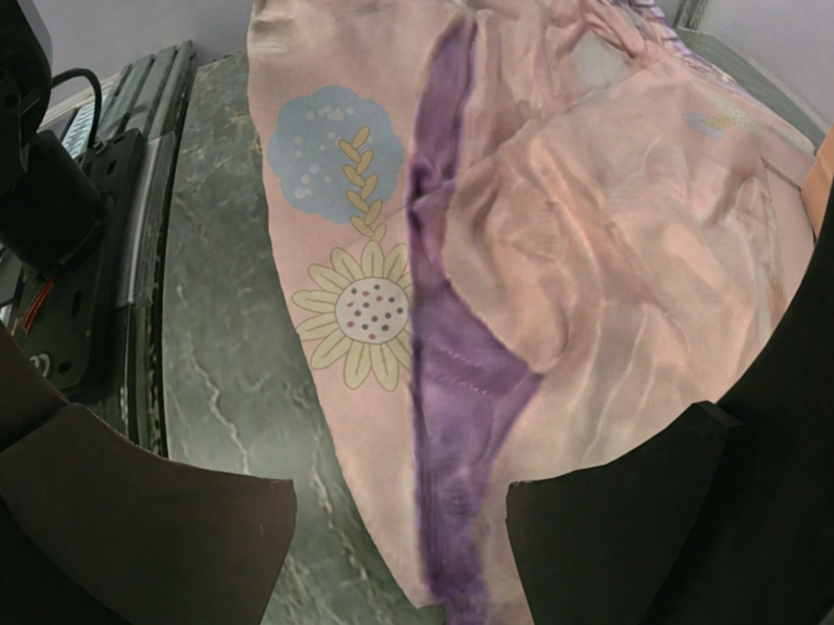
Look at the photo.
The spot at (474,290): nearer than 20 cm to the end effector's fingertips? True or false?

True

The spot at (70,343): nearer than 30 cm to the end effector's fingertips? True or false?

True

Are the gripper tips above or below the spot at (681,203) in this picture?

Below

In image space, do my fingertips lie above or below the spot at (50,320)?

Below

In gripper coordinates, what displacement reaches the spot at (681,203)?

Right by 16.3 cm, up by 7.6 cm, forward by 13.0 cm

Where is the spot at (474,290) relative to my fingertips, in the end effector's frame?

Right by 3.0 cm, up by 3.1 cm, forward by 8.4 cm

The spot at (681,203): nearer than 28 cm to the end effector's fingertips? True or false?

True

